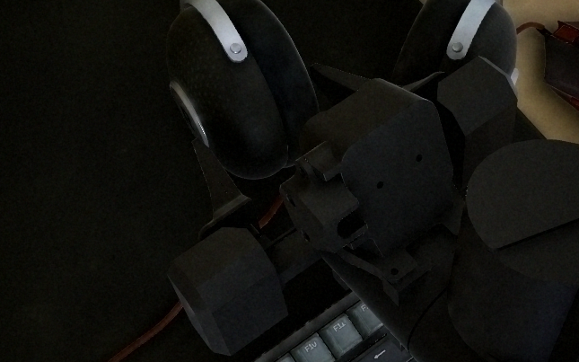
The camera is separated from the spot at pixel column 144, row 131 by 504 mm.
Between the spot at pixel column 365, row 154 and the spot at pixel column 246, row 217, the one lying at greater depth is the spot at pixel column 246, row 217.
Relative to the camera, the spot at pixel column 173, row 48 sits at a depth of 439 mm.
